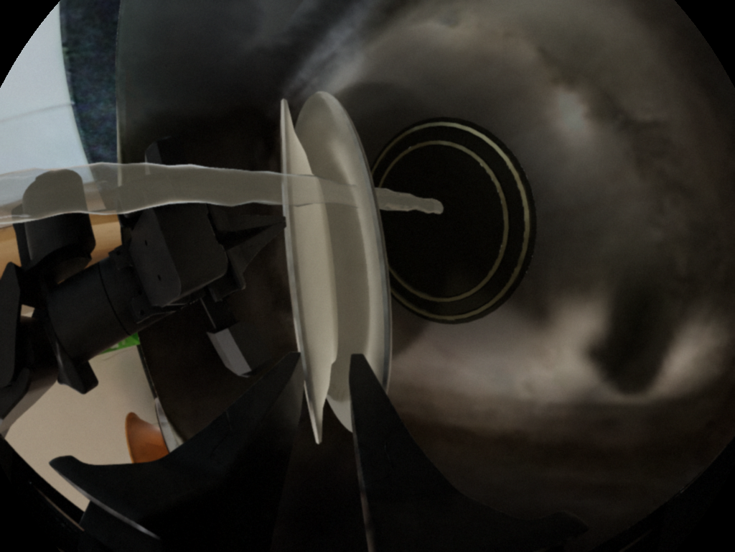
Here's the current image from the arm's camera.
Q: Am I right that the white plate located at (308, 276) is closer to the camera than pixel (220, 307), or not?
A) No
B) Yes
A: B) Yes
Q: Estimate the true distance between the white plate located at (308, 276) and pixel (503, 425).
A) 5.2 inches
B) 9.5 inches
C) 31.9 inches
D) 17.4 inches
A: A) 5.2 inches
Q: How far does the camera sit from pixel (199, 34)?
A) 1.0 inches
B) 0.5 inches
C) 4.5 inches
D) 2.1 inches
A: C) 4.5 inches
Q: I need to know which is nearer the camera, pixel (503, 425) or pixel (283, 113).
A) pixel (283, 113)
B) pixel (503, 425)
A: A) pixel (283, 113)
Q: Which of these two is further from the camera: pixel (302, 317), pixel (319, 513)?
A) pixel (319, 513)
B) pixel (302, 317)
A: A) pixel (319, 513)
